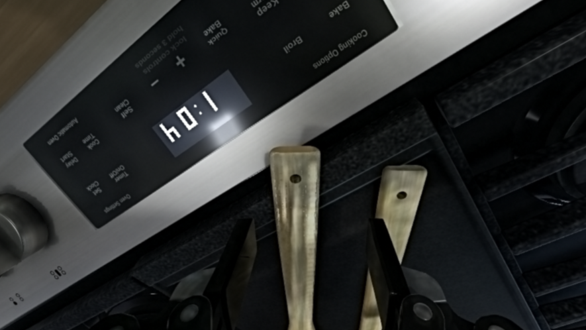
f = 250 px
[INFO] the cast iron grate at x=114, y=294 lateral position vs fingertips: 0.152 m to the left
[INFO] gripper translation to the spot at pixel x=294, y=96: 0.010 m to the left / 0.056 m up / 0.045 m forward
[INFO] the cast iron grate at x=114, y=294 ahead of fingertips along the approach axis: 0.038 m
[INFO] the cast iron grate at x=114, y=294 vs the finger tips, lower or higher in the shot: lower
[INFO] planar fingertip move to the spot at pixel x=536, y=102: 0.159 m to the right / 0.044 m up
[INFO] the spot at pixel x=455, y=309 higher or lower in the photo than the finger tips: lower
